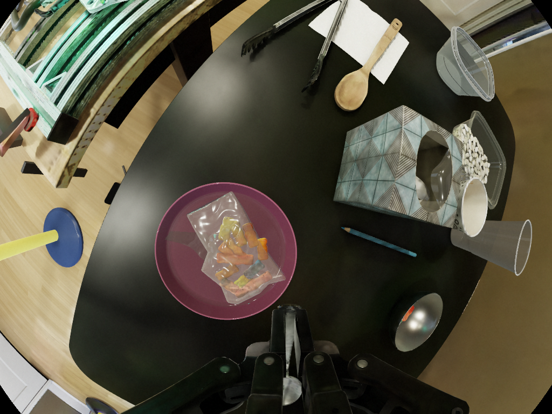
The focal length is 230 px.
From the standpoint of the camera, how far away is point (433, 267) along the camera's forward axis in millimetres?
374

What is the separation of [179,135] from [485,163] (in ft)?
2.016

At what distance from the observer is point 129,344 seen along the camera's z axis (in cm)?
27.8

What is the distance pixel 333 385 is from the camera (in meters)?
0.065

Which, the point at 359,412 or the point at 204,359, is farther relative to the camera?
the point at 204,359

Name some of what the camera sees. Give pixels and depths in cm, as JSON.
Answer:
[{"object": "empty clear plastic container", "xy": [452, 59], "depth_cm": 28.3}, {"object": "round bowl", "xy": [399, 333], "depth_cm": 34.9}, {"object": "translucent plastic cup", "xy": [497, 237], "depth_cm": 25.2}, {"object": "patterned tissue box", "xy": [378, 167], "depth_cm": 22.0}, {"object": "wooden spoon", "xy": [358, 83], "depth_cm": 30.5}, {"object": "clear plastic packet", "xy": [250, 261], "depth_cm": 27.8}]

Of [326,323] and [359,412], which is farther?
[326,323]

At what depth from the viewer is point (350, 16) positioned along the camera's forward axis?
303mm

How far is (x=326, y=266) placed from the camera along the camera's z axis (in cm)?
32.7

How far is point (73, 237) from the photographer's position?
83.5cm

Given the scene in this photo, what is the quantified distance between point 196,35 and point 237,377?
431mm

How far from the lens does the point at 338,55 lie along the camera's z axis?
30.7 centimetres

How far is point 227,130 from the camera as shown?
287mm

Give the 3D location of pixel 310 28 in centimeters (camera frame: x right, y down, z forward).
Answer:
(5.8, -30.1, 29.5)

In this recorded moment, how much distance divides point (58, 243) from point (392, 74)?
1530mm

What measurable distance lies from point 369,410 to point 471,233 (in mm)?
324

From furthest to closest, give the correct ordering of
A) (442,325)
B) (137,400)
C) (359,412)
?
1. (442,325)
2. (137,400)
3. (359,412)

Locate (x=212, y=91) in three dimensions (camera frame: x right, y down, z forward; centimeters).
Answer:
(-8.8, -16.1, 27.8)
